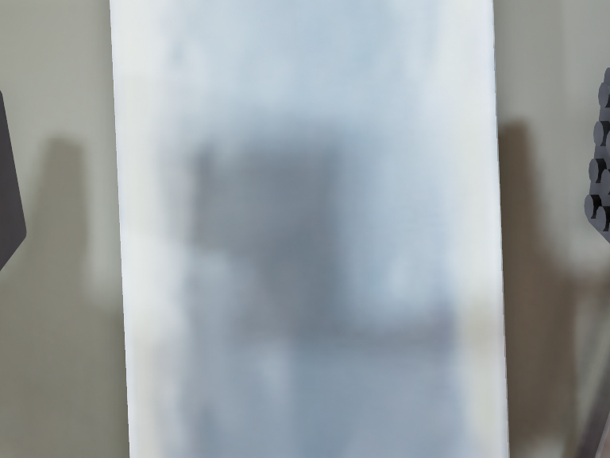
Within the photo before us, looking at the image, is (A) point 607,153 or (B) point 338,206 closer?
(A) point 607,153

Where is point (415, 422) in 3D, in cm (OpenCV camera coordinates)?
(1.7, 3.0, 11.9)

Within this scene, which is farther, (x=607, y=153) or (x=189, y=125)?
(x=189, y=125)

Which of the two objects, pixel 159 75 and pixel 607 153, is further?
pixel 159 75

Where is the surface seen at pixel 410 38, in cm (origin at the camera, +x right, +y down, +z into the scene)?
(1.6, -2.9, 11.8)

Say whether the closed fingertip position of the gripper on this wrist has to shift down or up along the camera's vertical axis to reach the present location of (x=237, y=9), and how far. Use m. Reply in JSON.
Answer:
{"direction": "up", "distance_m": 0.019}

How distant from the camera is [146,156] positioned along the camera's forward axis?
0.386 feet

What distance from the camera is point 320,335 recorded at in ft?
0.389

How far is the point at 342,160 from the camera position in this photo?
11.8cm

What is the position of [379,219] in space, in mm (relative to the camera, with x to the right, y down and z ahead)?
(11, -1, 119)

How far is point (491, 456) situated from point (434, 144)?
49 millimetres

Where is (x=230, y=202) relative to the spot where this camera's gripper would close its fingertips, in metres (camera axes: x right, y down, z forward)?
(-0.010, 0.010, 0.007)

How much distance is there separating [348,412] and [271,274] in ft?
0.080

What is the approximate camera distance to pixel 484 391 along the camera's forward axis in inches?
4.70

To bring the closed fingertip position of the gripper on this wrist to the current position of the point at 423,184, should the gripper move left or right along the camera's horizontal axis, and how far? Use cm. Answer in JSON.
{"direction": "right", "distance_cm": 1.9}

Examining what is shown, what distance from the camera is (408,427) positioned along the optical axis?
0.391ft

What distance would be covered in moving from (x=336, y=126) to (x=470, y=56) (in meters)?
0.023

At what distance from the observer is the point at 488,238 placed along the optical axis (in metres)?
0.119

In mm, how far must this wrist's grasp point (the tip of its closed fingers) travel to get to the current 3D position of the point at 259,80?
12

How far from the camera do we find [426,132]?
0.118 meters

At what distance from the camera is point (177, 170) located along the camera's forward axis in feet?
0.386

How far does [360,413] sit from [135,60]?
0.064m

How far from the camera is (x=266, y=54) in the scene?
4.63 inches

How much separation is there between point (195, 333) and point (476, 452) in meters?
0.047

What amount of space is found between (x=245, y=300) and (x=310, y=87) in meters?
0.034
